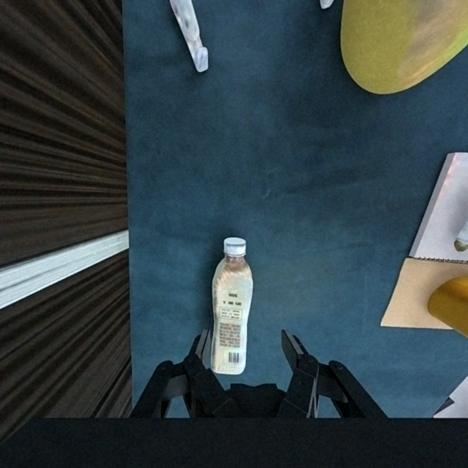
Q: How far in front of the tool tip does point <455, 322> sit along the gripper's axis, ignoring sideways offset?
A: 61 millimeters
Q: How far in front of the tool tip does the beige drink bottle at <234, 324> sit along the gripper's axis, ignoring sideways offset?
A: 45 millimeters
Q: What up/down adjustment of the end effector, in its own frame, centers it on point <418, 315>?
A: down: 28 millimeters
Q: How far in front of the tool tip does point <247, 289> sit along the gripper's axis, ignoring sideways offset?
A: 24 millimeters
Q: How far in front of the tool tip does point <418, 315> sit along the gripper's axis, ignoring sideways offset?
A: 100 millimeters
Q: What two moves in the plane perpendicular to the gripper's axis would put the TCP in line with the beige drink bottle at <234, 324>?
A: left: 13 millimeters, down: 13 millimeters
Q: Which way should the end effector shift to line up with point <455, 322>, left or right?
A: right
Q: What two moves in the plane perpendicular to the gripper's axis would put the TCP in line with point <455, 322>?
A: right: 332 millimeters, down: 18 millimeters
